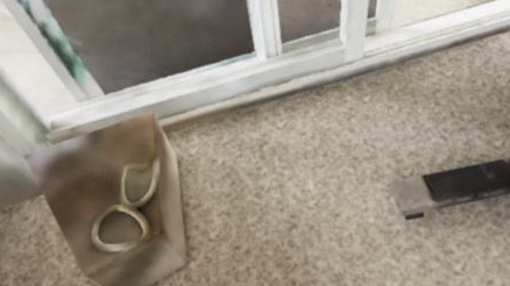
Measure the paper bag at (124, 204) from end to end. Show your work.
Real span ~ 35.9 cm
Edge pixels: (88, 133), (161, 277)
Span in pixels = sqrt((161 - 88)**2 + (277 - 133)**2) = 161 px
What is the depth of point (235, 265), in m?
1.021
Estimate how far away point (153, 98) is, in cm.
116.5
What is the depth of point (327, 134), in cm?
119.0
